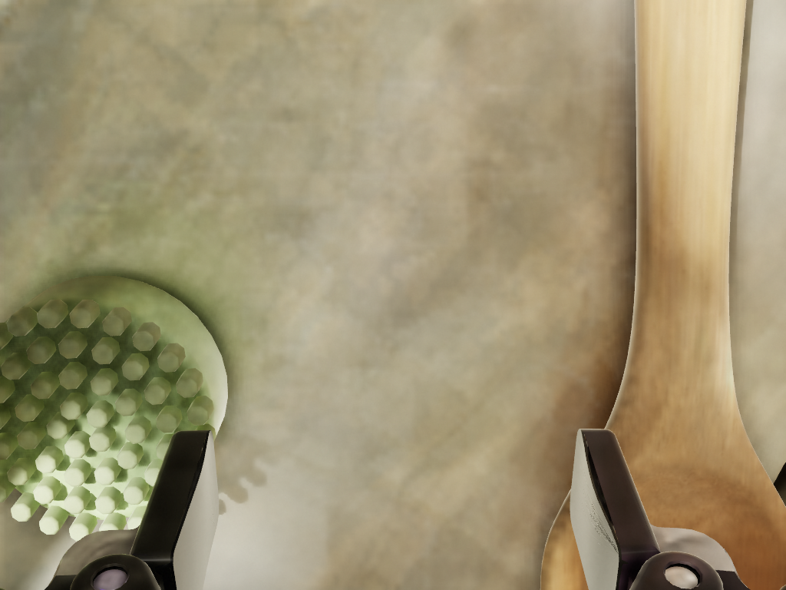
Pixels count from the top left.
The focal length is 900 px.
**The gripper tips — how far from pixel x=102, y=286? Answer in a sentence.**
It measures 8.4 centimetres.

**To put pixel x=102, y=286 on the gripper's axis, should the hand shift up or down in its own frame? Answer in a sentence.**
For pointing at pixel x=102, y=286, the required vertical shift in the gripper frame is up.

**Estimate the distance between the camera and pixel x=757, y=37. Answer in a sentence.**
Pixel x=757, y=37 sits about 20.8 centimetres away.

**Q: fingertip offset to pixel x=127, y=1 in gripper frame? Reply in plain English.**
6.1 centimetres left, 8.1 centimetres up and 6.1 centimetres forward to reach pixel x=127, y=1.

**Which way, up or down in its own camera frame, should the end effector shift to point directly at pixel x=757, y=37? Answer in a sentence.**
It's up.

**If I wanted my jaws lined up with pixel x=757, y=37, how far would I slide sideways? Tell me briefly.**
Best guess: 8.4 centimetres right.

